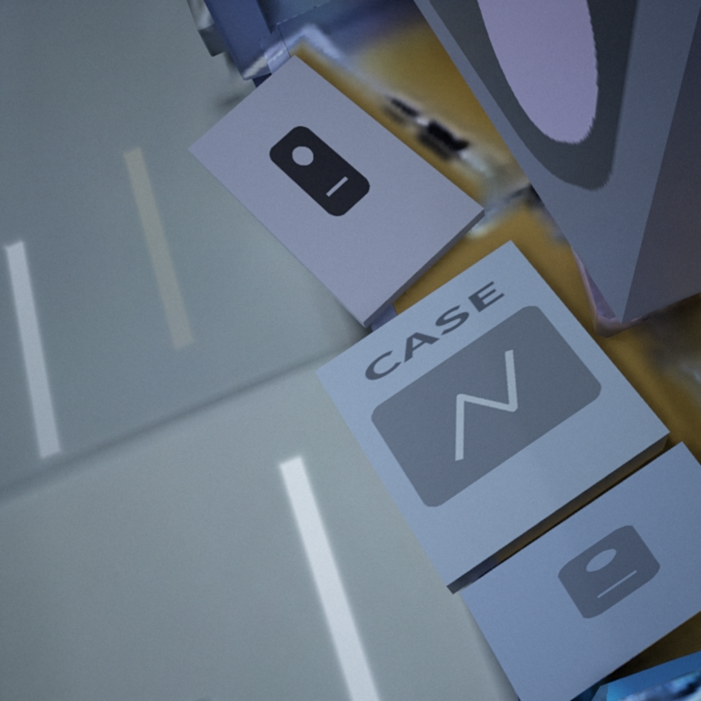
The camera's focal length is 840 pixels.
(1) In the actual world, the flat blue-grey box @ (x=616, y=606) is how far from the flat lilac-white box @ (x=287, y=170)?
Solution: 32.7 cm
(2) quick q: the flat blue-grey box @ (x=616, y=606) under 20 cm from the cam? Answer yes or no.
Solution: No
(3) Depth estimate for the flat lilac-white box @ (x=287, y=170), please.
Solution: 54.2 cm
(4) What distance separates the surface at (x=265, y=531) from the surface at (x=172, y=123)?
Solution: 34.4 cm
(5) Which is farther out, the surface at (x=265, y=531) or the surface at (x=474, y=411)?
Solution: The surface at (x=265, y=531)
(6) Checking: how far is the surface at (x=267, y=8) from the surface at (x=582, y=151)?
Solution: 47.9 cm
(7) Next: the surface at (x=210, y=357) or the surface at (x=582, y=151), which is closer to the camera?
Solution: The surface at (x=582, y=151)
(8) What's the depth to the surface at (x=36, y=299)?
Solution: 63.3 cm
